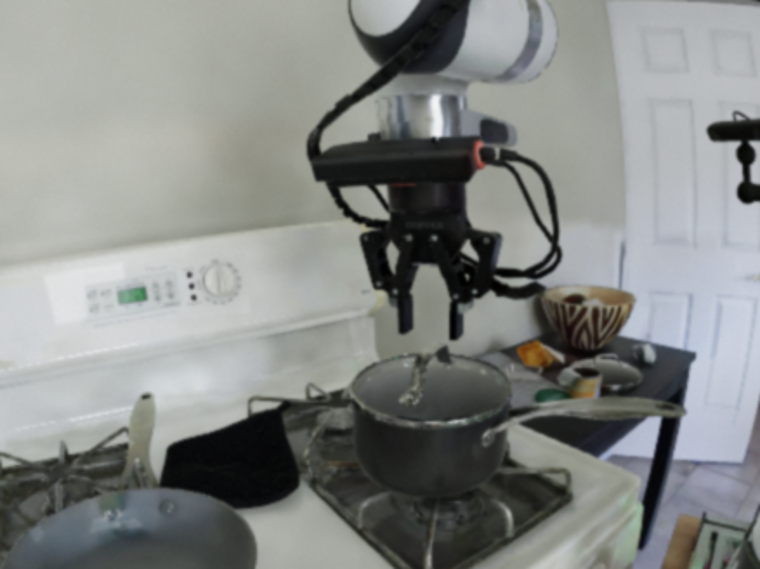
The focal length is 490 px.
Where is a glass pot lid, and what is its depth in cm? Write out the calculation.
Location: (391, 396)
Edge pixels: (350, 385), (511, 385)
Apparent span = 511 − 350 = 161 px
Real span ≈ 16.8 cm
Distance from the camera = focal length × real span / apparent span = 490 × 16.8 / 161 = 51.1 cm
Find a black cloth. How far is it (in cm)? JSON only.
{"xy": [248, 460], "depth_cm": 60.2}
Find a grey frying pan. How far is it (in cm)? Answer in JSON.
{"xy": [183, 562], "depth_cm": 36.8}
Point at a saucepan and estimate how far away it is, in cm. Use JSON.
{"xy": [405, 448], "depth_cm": 42.8}
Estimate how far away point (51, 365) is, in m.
0.620
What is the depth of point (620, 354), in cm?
127.5
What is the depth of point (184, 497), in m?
0.410
